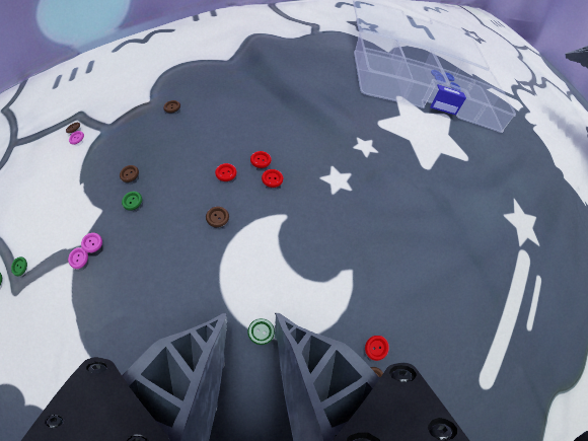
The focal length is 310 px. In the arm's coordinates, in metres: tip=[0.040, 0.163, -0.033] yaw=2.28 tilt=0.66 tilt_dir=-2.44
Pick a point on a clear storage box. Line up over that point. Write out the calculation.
Clear storage box: pixel (399, 49)
Spot straight below the gripper: (251, 333)
Gap right in the picture ≈ 0.114 m
Gap up in the picture ≈ 0.196 m
Picture right, in the arm's axes = (cos(yaw), sin(yaw)) = (cos(2.28), sin(2.28)) = (-0.651, 0.759)
Picture up, in the arm's axes = (-sin(yaw), cos(yaw)) = (-0.759, -0.651)
Move = gap right · picture right + gap up · picture up = 0.114 · (-0.651, 0.759) + 0.196 · (-0.759, -0.651) = (-0.223, -0.041) m
New position = tip + move = (0.040, 0.163) + (-0.223, -0.041) = (-0.183, 0.122) m
Distance to move = √((-0.223)² + (-0.041)²) = 0.227 m
Already lined up (within 0.02 m)? 0.227 ≥ 0.02, so no
